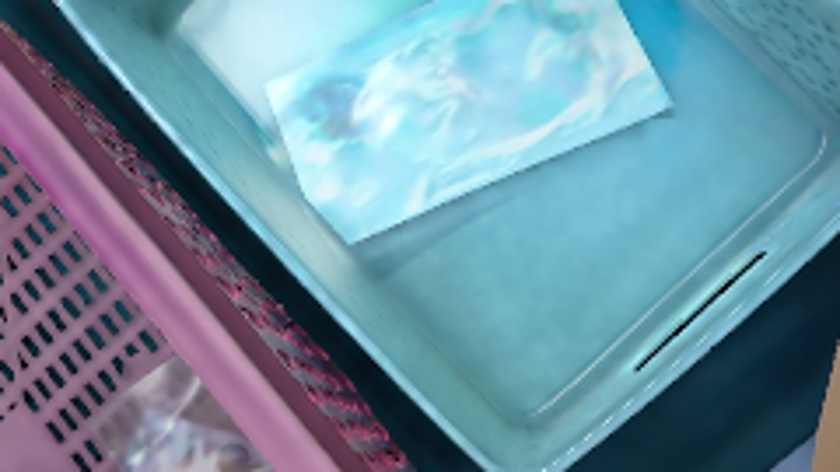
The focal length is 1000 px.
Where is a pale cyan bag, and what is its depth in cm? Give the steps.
Location: (519, 50)
Opposite edges: (297, 174), (626, 18)
Apparent span = sqrt((626 - 297)^2 + (174 - 18)^2) = 364 px
Real span ≈ 17.3 cm
Depth = focal length * real span / apparent span = 1000 * 17.3 / 364 = 47.5 cm
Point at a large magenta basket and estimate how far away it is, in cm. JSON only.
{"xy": [134, 242], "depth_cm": 23.1}
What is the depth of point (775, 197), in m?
0.456
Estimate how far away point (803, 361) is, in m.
0.456
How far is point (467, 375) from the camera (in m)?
0.482
